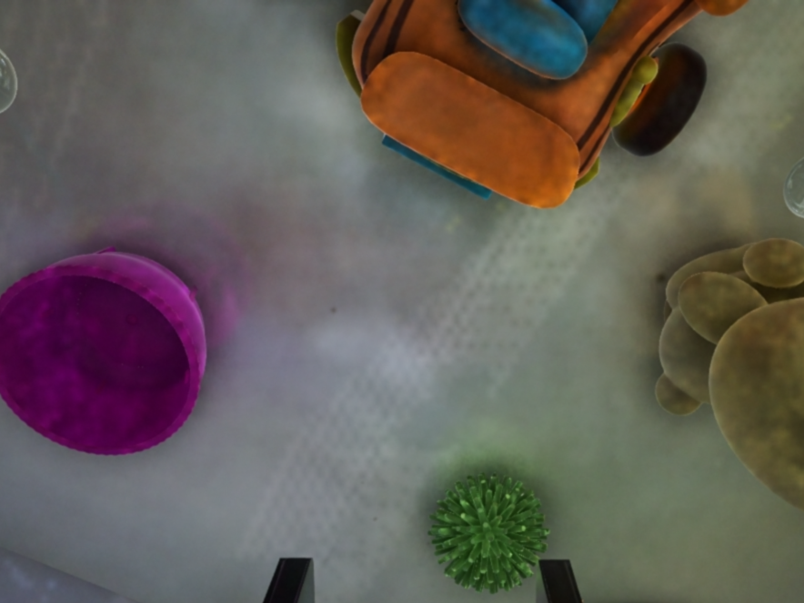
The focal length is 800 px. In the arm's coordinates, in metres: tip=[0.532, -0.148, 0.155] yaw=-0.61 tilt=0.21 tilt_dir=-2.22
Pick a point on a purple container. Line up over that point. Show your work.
Purple container: at (138, 413)
Going straight down, the gripper lands at: (427, 400)
Error right in the image ≈ -0.090 m
Error up in the image ≈ 0.005 m
Image right, in the arm's axes = (cos(yaw), sin(yaw)) = (cos(-0.61), sin(-0.61)) = (0.820, -0.573)
Image up, in the arm's axes = (-sin(yaw), cos(yaw)) = (0.573, 0.820)
Move = error right · image right + error up · image up = -0.090 · (0.820, -0.573) + 0.005 · (0.573, 0.820) = (-0.071, 0.056) m
Target = tip + move = (0.532, -0.148) + (-0.071, 0.056) = (0.461, -0.092) m
Length of the move = √((-0.071)² + 0.056²) = 0.090 m
Lined up to begin with (within 0.02 m)? 0.090 ≥ 0.02, so no
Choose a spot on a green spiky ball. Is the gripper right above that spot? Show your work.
Green spiky ball: at (494, 542)
Going straight down, the gripper lands at: (427, 400)
Error right in the image ≈ 0.021 m
Error up in the image ≈ -0.034 m
Image right, in the arm's axes = (cos(yaw), sin(yaw)) = (cos(-0.61), sin(-0.61)) = (0.820, -0.573)
Image up, in the arm's axes = (-sin(yaw), cos(yaw)) = (0.573, 0.820)
Move = error right · image right + error up · image up = 0.021 · (0.820, -0.573) + (-0.034) · (0.573, 0.820) = (-0.002, -0.040) m
Target = tip + move = (0.532, -0.148) + (-0.002, -0.040) = (0.530, -0.188) m
Length of the move = √((-0.002)² + (-0.040)²) = 0.040 m
Lined up (within 0.02 m)? 0.040 ≥ 0.02, so no
